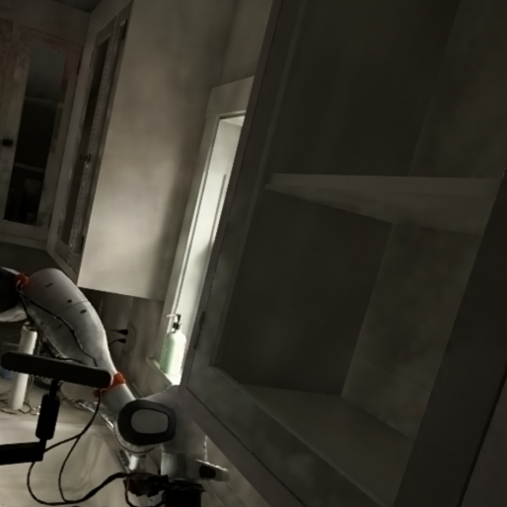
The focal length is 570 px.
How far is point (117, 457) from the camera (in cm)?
177.6
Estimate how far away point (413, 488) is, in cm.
49.2
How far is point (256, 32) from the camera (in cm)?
168.5
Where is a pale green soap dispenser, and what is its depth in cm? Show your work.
Pixel: (172, 350)
Edges: (168, 373), (177, 329)
Span in pixels = √((177 - 168)² + (373 - 329)²) = 45 px
Actual span ≈ 14.8 cm
Depth = focal length · actual span / span in pixels = 570 · 14.8 / 45 = 187.5 cm
